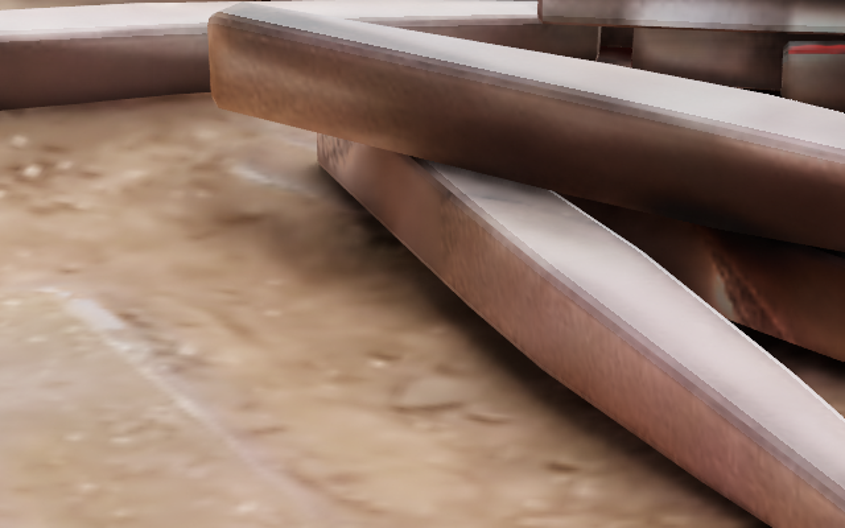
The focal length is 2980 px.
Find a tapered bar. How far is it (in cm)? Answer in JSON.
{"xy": [745, 401], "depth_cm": 42.5}
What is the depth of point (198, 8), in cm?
60.7
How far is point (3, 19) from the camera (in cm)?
59.2
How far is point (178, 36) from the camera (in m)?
0.594
